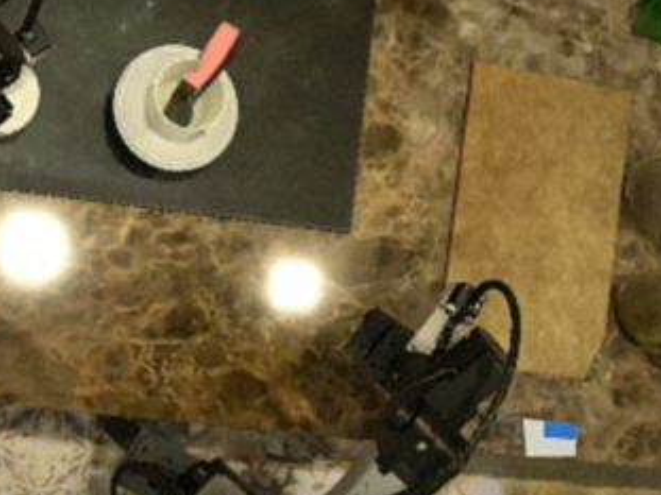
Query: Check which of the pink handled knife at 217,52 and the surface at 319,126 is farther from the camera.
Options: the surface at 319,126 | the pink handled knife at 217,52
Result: the surface at 319,126
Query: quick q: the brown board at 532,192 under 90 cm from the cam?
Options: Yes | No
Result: No
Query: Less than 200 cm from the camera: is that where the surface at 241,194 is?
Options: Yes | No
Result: Yes
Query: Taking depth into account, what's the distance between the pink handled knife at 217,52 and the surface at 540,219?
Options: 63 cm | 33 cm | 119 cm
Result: 63 cm
